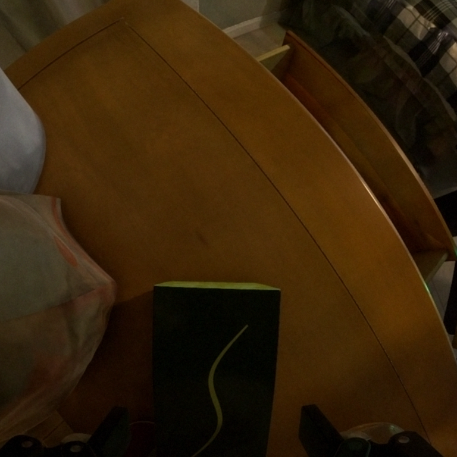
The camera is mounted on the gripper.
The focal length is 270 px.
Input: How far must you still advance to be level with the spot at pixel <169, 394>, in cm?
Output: 0.6 cm.
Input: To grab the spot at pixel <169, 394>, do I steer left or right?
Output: Left.
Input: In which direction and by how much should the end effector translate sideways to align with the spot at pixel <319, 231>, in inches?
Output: Right: 3.7 in.
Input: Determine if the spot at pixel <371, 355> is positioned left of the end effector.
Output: No.
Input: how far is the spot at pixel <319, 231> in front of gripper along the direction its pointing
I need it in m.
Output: 0.090 m.
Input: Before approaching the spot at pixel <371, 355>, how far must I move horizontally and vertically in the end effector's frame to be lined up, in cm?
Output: Right: 15.2 cm and down: 1.0 cm.
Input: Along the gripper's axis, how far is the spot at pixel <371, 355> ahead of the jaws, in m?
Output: 0.090 m.
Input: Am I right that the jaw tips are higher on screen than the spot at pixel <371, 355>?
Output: No.
